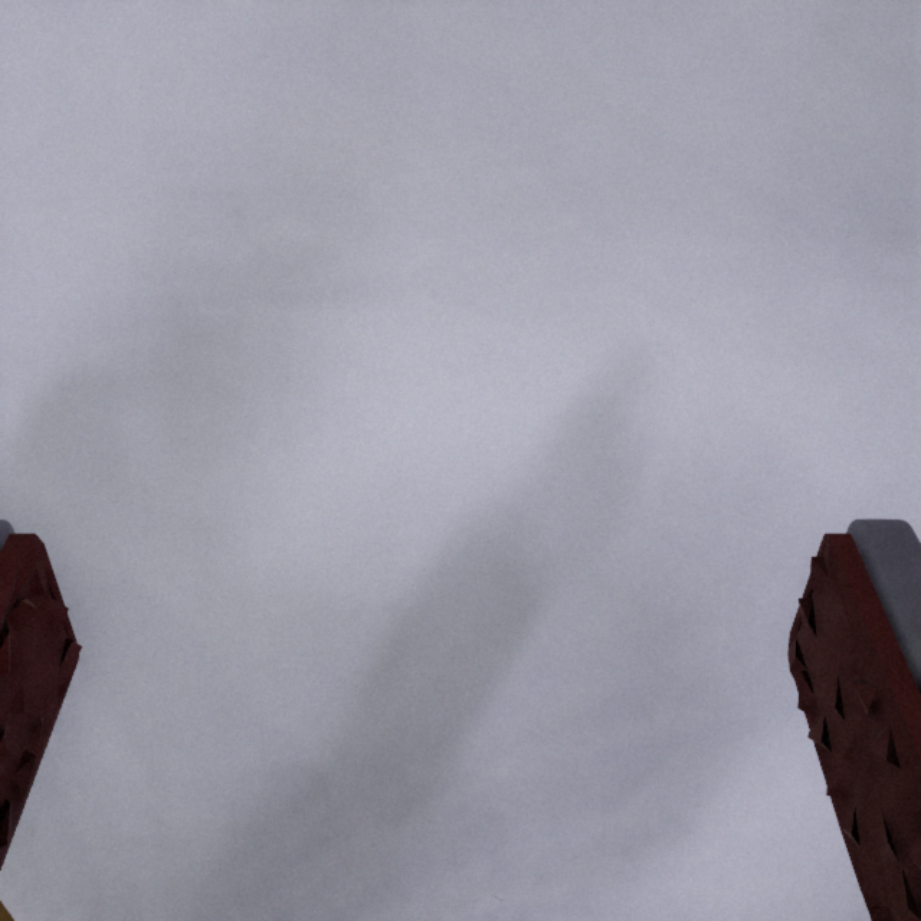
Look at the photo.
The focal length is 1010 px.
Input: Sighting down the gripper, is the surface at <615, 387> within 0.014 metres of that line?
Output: nope
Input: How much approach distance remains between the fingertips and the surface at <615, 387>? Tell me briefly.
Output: Close to 0.05 metres.
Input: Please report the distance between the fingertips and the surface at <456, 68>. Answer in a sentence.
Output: The gap is 0.08 metres.
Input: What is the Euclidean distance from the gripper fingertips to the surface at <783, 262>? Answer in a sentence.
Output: I'd put it at 0.08 metres.
